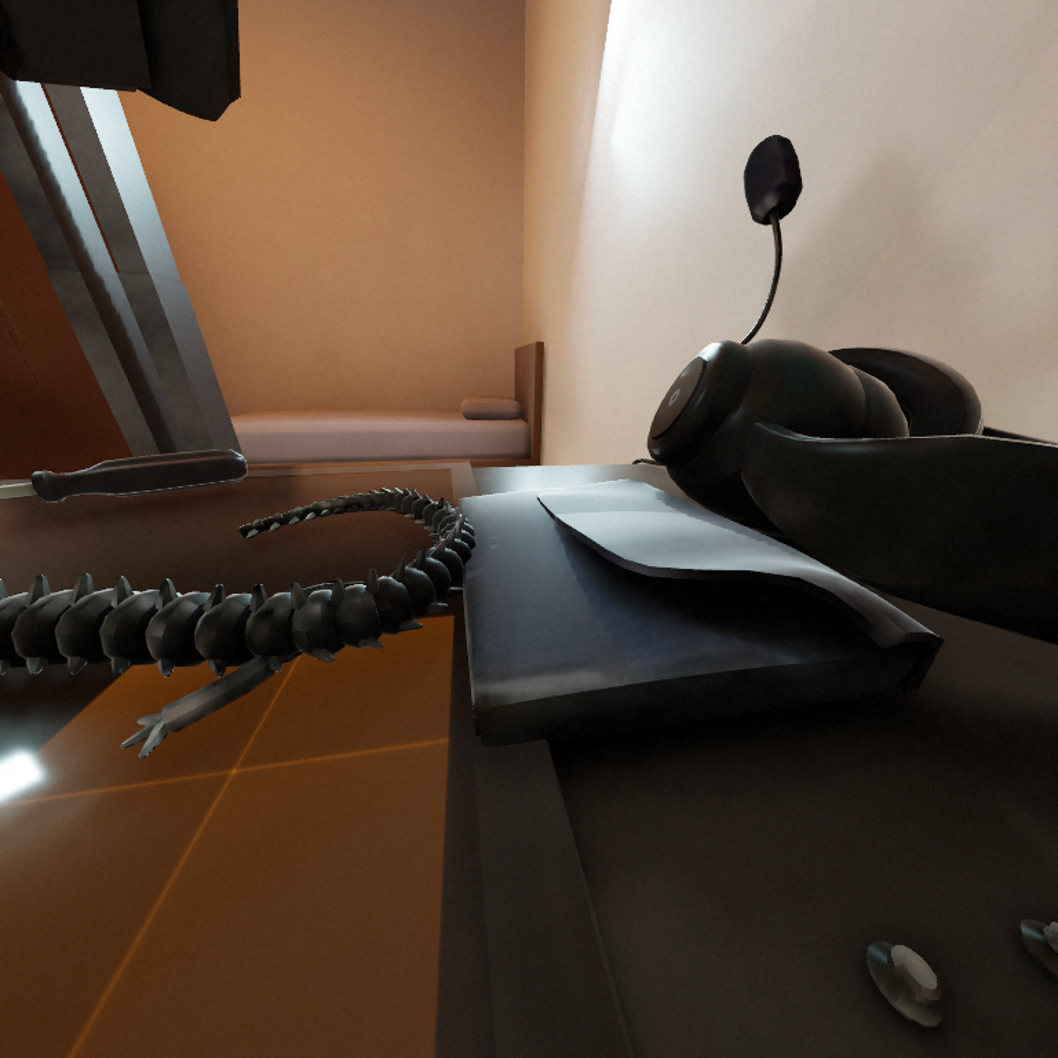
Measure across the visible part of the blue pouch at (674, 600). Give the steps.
Physical span ≈ 8.5 cm
Opposite edges: (465, 624), (853, 581)
Apparent span = √((853 − 465)² + (624 − 581)²) = 390 px
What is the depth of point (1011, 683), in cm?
8.8
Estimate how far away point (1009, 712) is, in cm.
8.1
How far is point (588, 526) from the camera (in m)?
0.110
